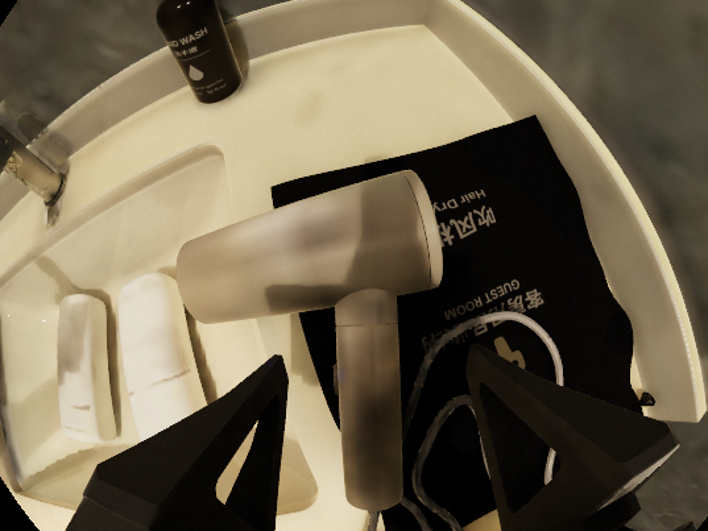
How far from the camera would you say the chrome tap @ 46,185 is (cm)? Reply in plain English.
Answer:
Maybe 22.4 centimeters.
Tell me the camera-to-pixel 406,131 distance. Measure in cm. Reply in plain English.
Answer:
I'd estimate 24.4 centimeters.
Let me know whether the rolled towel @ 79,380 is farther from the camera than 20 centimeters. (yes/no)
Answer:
yes
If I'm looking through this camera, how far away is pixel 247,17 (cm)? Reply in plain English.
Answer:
Depth: 23.4 centimeters.
